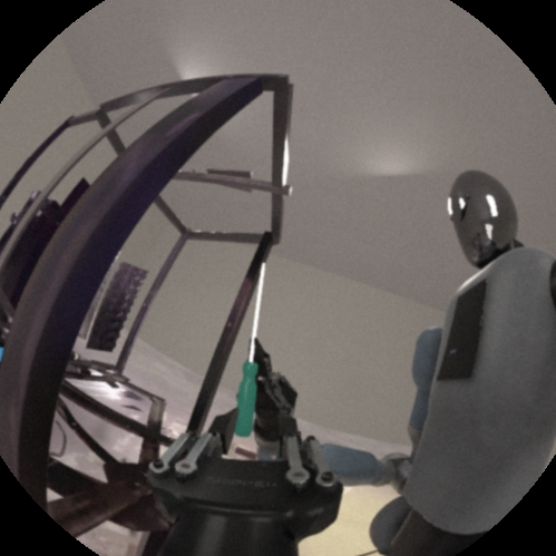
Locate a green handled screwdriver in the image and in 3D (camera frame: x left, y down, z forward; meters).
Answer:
(249, 393), at (0.034, 0.136, 0.240)

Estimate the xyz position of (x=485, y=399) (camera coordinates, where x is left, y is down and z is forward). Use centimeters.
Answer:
(-22.0, 12.8, 14.3)

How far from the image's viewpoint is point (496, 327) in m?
0.172

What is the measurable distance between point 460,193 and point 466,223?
6.8cm

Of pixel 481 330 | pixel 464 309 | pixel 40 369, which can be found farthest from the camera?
pixel 464 309

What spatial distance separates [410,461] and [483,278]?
47.5 cm

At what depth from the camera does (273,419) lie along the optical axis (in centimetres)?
30.2

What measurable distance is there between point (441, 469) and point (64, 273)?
385 mm

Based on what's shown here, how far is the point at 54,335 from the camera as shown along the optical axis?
0.073 metres

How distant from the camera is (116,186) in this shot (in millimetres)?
107

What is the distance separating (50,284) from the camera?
0.077 metres

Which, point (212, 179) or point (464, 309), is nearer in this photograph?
point (464, 309)

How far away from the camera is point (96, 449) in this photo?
167mm

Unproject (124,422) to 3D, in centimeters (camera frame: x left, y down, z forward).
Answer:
(27.5, 25.8, 28.0)

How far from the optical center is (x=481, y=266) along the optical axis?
0.284 meters

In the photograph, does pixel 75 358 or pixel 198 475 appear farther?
pixel 75 358

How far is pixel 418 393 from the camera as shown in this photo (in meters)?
0.401

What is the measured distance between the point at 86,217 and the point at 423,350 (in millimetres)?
557
